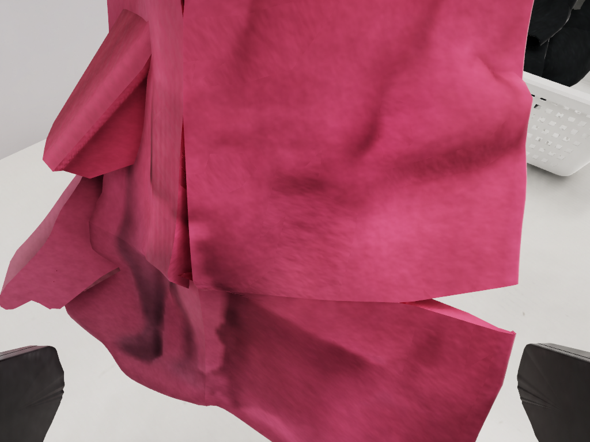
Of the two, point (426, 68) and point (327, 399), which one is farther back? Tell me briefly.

Point (327, 399) is further.

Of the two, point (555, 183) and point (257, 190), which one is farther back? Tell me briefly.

Point (555, 183) is further.

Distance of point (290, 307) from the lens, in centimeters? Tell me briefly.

It's about 11.2 cm away.

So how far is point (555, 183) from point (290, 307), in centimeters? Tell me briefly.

It comes to 52.5 cm.

